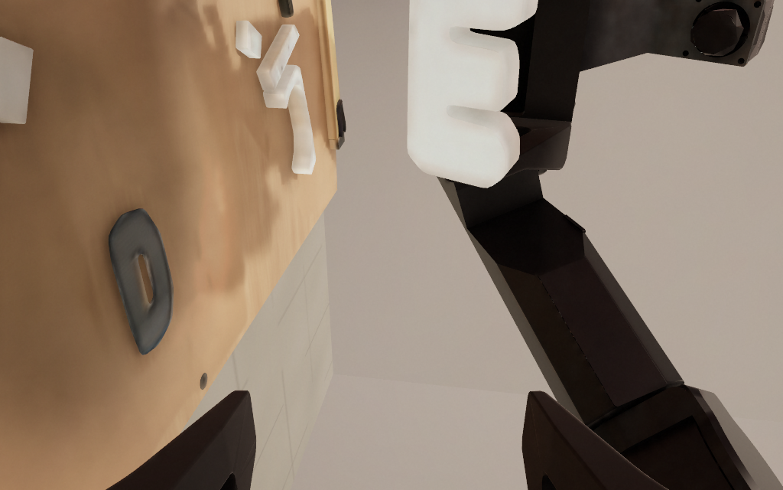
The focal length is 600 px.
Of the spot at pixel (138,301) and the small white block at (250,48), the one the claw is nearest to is the spot at pixel (138,301).
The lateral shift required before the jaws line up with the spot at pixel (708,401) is twenty-three centimetres to the right.
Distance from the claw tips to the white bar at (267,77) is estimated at thirty-one centimetres.
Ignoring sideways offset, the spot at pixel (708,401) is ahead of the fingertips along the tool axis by twenty-four centimetres.
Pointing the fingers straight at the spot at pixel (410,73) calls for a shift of one centimetre to the right and four centimetres up.
